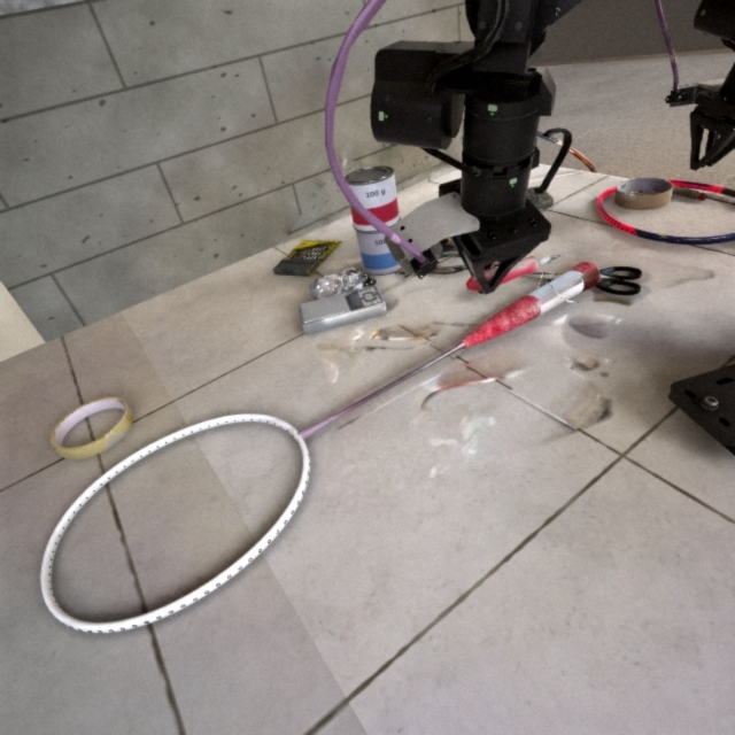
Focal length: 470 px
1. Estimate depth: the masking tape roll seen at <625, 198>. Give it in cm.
Judging by eye, the masking tape roll seen at <625, 198> is 77.1 centimetres from the camera.
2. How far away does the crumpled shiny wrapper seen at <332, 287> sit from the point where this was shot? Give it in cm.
Seen from the camera, the crumpled shiny wrapper seen at <332, 287> lies at a depth of 68.6 centimetres.
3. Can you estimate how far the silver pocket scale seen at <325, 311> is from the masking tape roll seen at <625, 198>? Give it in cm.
distance from the masking tape roll seen at <625, 198> to the silver pocket scale seen at <325, 311> is roughly 53.2 centimetres
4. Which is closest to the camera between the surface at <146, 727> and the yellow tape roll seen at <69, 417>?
In this photo, of the surface at <146, 727> and the yellow tape roll seen at <69, 417>, the one closer to the camera is the surface at <146, 727>.
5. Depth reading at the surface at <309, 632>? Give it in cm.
The distance from the camera to the surface at <309, 632> is 34.1 centimetres.
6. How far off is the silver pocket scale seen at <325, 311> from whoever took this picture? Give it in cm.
The silver pocket scale seen at <325, 311> appears at a camera distance of 64.6 centimetres.
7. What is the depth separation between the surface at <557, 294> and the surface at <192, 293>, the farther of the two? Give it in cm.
Along the optical axis, the surface at <192, 293> is offset behind the surface at <557, 294> by 23.0 centimetres.
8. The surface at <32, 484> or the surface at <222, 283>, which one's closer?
For the surface at <222, 283> versus the surface at <32, 484>, closer to the camera is the surface at <32, 484>.
